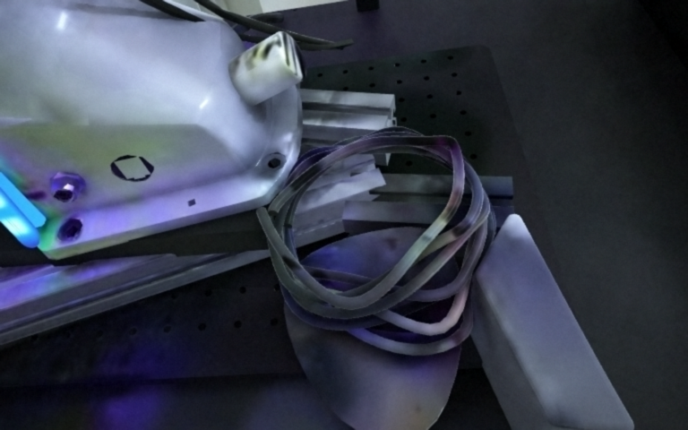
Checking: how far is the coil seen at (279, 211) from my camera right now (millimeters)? approximately 251 millimetres
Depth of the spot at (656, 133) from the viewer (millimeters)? approximately 358 millimetres
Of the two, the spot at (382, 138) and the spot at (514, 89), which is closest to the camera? the spot at (382, 138)
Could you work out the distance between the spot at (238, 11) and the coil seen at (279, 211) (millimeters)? approximately 1278 millimetres
